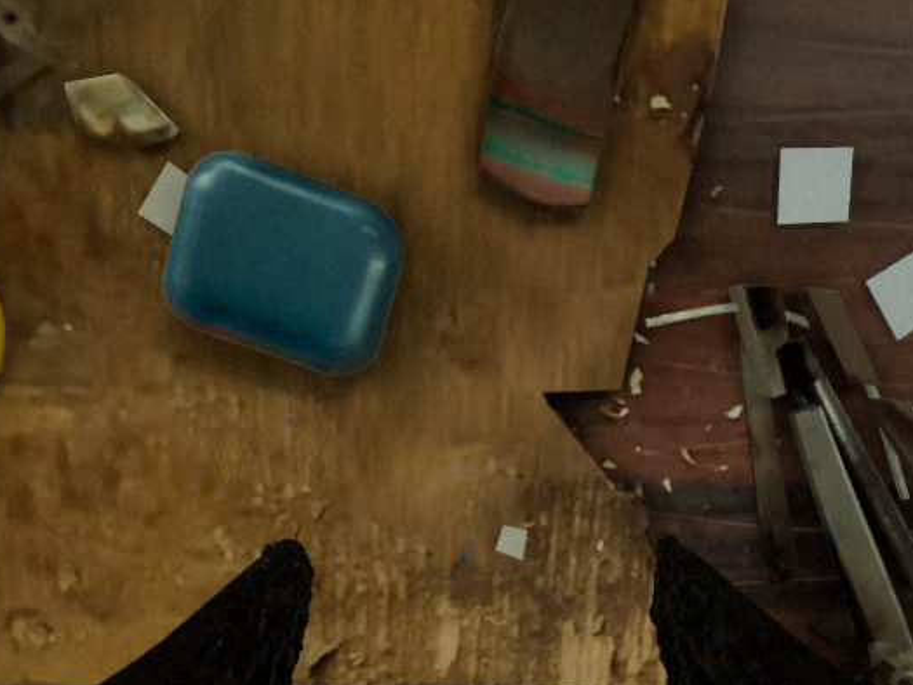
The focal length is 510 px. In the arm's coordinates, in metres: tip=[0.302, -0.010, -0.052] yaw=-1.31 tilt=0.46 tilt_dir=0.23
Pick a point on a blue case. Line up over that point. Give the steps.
Blue case: at (331, 273)
Spot straight below the gripper: (476, 496)
Gap right in the image ≈ -0.034 m
Gap up in the image ≈ 0.061 m
Image right, in the arm's axes = (cos(yaw), sin(yaw)) = (cos(-1.31), sin(-1.31)) = (0.258, -0.966)
Image up, in the arm's axes = (-sin(yaw), cos(yaw)) = (0.966, 0.258)
Move = gap right × image right + gap up × image up = -0.034 × (0.258, -0.966) + 0.061 × (0.966, 0.258) = (0.050, 0.049) m
Goal = tip + move = (0.302, -0.010) + (0.050, 0.049) = (0.352, 0.039) m
Length of the move = √(0.050² + 0.049²) = 0.070 m
Already lined up (within 0.02 m)? 0.070 ≥ 0.02, so no
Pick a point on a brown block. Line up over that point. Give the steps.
Brown block: at (564, 54)
Spot straight below the gripper: (476, 496)
Gap right in the image ≈ 0.022 m
Gap up in the image ≈ 0.115 m
Image right, in the arm's axes = (cos(yaw), sin(yaw)) = (cos(-1.31), sin(-1.31)) = (0.258, -0.966)
Image up, in the arm's axes = (-sin(yaw), cos(yaw)) = (0.966, 0.258)
Move = gap right × image right + gap up × image up = 0.022 × (0.258, -0.966) + 0.115 × (0.966, 0.258) = (0.117, 0.008) m
Goal = tip + move = (0.302, -0.010) + (0.117, 0.008) = (0.419, -0.002) m
Length of the move = √(0.117² + 0.008²) = 0.117 m
Already lined up (within 0.02 m)? 0.117 ≥ 0.02, so no
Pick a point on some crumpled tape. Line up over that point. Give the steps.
Crumpled tape: at (138, 127)
Spot straight below the gripper: (476, 496)
Gap right in the image ≈ -0.085 m
Gap up in the image ≈ 0.098 m
Image right, in the arm's axes = (cos(yaw), sin(yaw)) = (cos(-1.31), sin(-1.31)) = (0.258, -0.966)
Image up, in the arm's axes = (-sin(yaw), cos(yaw)) = (0.966, 0.258)
Move = gap right × image right + gap up × image up = -0.085 × (0.258, -0.966) + 0.098 × (0.966, 0.258) = (0.073, 0.107) m
Goal = tip + move = (0.302, -0.010) + (0.073, 0.107) = (0.375, 0.097) m
Length of the move = √(0.073² + 0.107²) = 0.130 m
Already lined up (within 0.02 m)? 0.130 ≥ 0.02, so no
